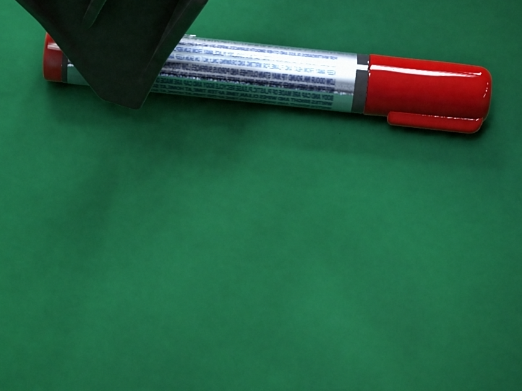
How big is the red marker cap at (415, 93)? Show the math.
Real size ~ 3.5 cm
Opposite edges: (367, 88), (490, 101)
Apparent size = sqrt((490 - 367)**2 + (101 - 88)**2) = 124 px
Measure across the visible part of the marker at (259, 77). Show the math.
Real size ~ 1.7 cm
Opposite edges: (257, 103), (263, 43)
Apparent size = sqrt((263 - 257)**2 + (103 - 43)**2) = 60 px
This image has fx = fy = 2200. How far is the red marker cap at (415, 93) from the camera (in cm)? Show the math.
Depth = focal length * real size / apparent size = 2200 * 3.5 / 124 = 62.1 cm
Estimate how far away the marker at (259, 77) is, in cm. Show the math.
Depth = focal length * real size / apparent size = 2200 * 1.7 / 60 = 62.3 cm
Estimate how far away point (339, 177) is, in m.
0.62
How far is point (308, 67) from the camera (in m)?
0.62
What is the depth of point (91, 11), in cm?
58.2
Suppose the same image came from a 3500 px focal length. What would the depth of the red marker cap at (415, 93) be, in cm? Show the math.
Depth = focal length * real size / apparent size = 3500 * 3.5 / 124 = 98.8 cm
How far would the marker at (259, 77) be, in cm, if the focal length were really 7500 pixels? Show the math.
Depth = focal length * real size / apparent size = 7500 * 1.7 / 60 = 212.5 cm
